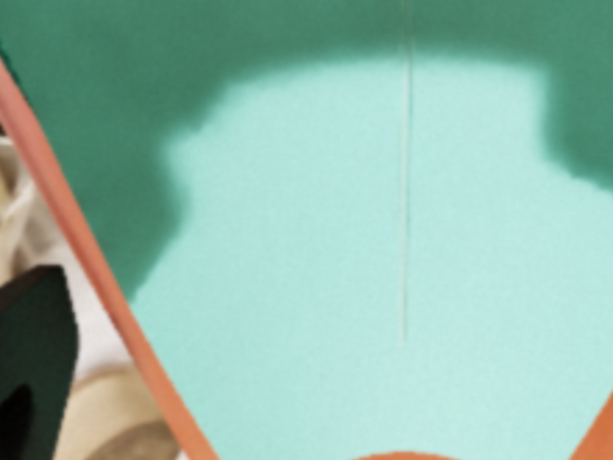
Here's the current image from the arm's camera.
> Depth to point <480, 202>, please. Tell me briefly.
Somewhere near 4.7 in.
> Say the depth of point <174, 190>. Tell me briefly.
The depth is 4.4 in.
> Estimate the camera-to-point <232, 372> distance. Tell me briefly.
Somewhere near 5.6 in.
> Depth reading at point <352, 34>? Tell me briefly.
It's 3.9 in away.
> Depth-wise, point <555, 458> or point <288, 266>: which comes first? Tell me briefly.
That would be point <288, 266>.
